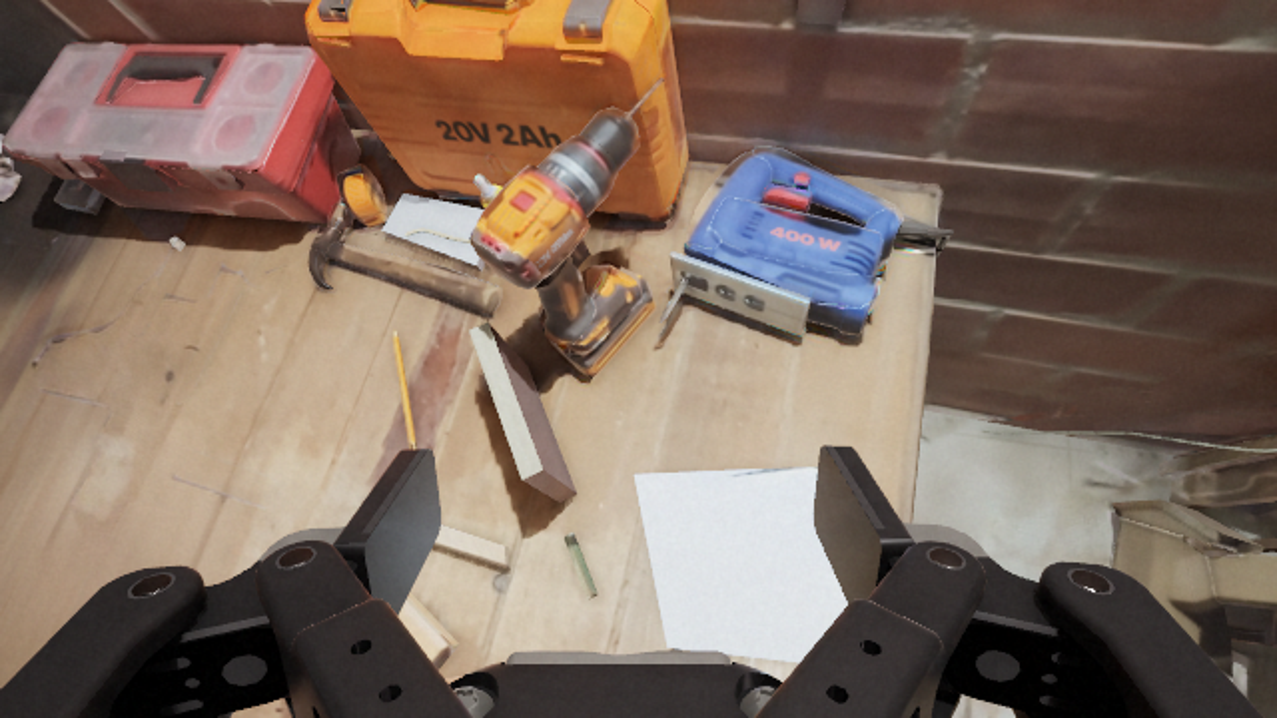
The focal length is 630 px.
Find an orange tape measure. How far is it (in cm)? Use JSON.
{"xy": [360, 192], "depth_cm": 74.0}
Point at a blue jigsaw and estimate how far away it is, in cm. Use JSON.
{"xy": [757, 272], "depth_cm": 61.6}
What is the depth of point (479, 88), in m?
0.57
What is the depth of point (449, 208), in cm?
75.4
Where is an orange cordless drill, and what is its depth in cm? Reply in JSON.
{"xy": [535, 220], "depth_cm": 46.1}
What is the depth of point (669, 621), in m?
0.55
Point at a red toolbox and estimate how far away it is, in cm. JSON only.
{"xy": [186, 144], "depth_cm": 67.6}
